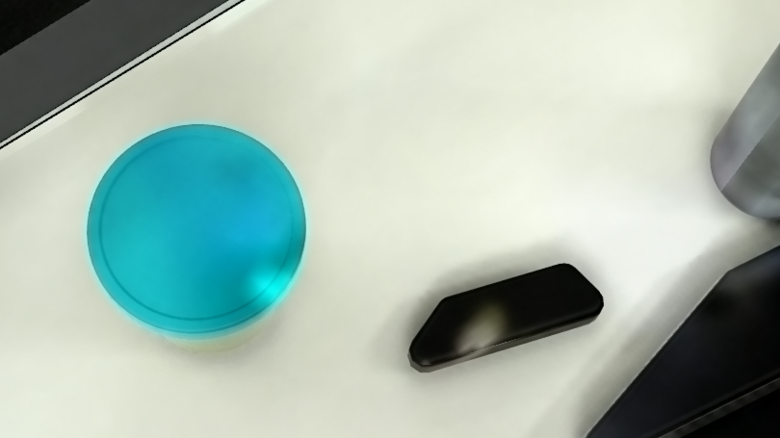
Along whichever side is longest, how long is the small black block (centimetres)? Leave out the unit.
7.0

Give me the width of the small black block, please. Report lengths in centimetres. Leave out the unit.
2.4

For this image, determine the depth of the small black block. Report lengths in centimetres. Leave out the unit.
54.3

